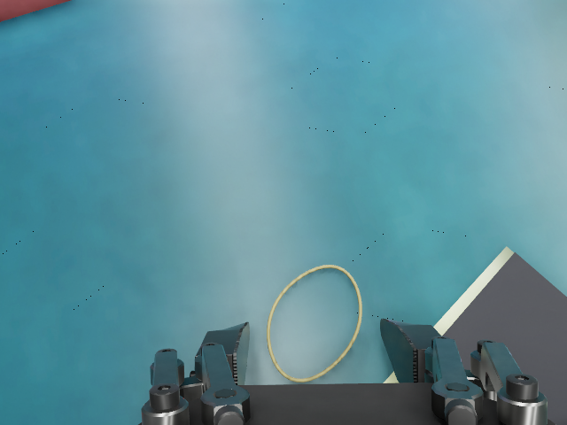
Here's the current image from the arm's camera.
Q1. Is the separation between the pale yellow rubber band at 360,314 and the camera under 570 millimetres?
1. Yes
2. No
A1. 1.

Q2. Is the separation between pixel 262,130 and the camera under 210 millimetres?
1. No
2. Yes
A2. 1.

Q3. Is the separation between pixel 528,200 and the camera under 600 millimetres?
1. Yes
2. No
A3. 1.

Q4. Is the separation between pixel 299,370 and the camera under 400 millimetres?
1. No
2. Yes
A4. 2.

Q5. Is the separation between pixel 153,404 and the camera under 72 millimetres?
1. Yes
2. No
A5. 2.

